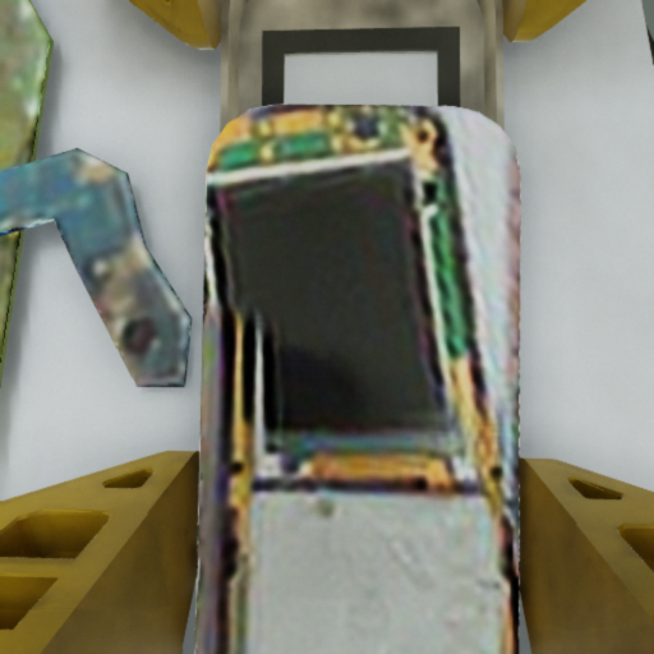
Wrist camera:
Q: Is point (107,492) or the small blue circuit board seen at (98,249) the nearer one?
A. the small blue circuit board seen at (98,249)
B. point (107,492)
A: B
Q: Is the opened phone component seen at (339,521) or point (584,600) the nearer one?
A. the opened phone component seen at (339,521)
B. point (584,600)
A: B
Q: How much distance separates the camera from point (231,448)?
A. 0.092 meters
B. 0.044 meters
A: A
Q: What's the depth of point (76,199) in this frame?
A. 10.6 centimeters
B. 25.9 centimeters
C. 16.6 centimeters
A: A
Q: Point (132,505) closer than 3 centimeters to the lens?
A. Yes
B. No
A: B
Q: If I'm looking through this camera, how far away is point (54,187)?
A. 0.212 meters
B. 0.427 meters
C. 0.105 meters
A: C
